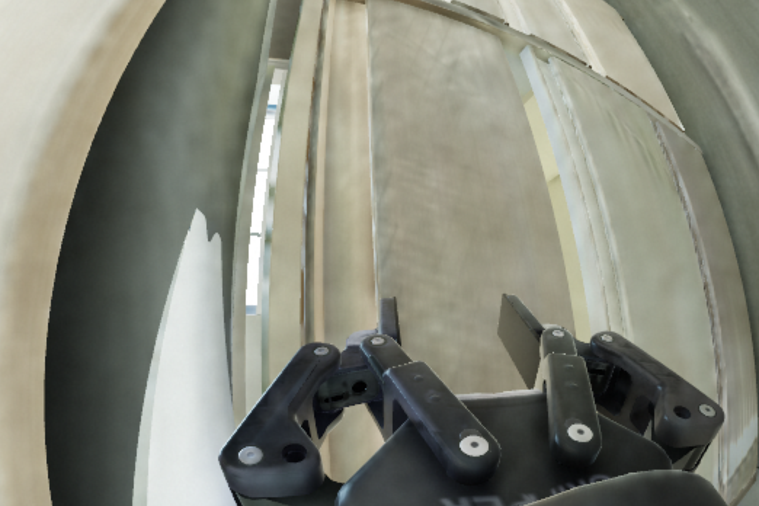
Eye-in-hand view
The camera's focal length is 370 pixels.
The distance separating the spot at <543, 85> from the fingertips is 0.314 m.
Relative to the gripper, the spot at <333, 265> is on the left.
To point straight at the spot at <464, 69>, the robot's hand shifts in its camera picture up.
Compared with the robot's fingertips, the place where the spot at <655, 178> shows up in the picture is higher.
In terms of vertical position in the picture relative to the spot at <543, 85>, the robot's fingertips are further down.
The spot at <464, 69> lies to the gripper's right.
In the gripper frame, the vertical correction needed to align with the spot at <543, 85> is 0.152 m up.
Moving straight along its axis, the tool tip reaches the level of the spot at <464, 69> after 0.202 m.
